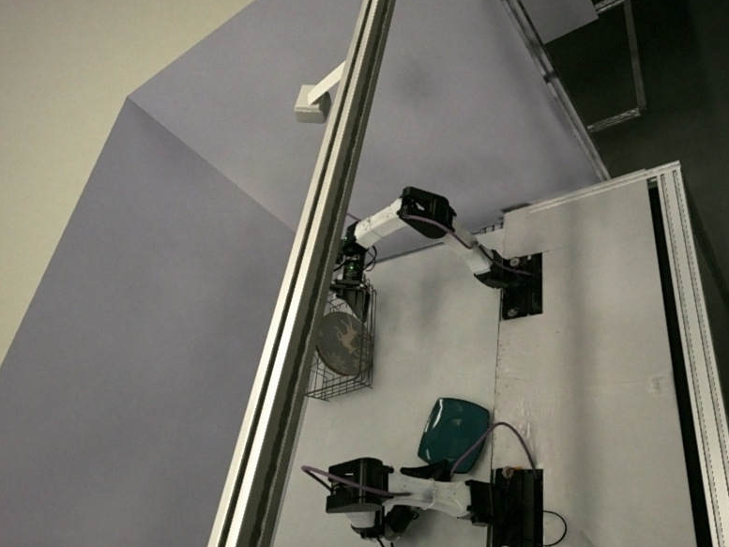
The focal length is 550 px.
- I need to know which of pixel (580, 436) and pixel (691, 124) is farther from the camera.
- Pixel (691, 124).
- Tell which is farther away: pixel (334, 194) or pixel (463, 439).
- Pixel (463, 439).
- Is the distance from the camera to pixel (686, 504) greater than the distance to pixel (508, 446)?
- No.
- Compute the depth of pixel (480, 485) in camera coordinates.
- 1.19 m.
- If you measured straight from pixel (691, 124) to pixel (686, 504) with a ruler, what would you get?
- 1.93 m.
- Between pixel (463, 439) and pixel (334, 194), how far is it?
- 1.08 m.
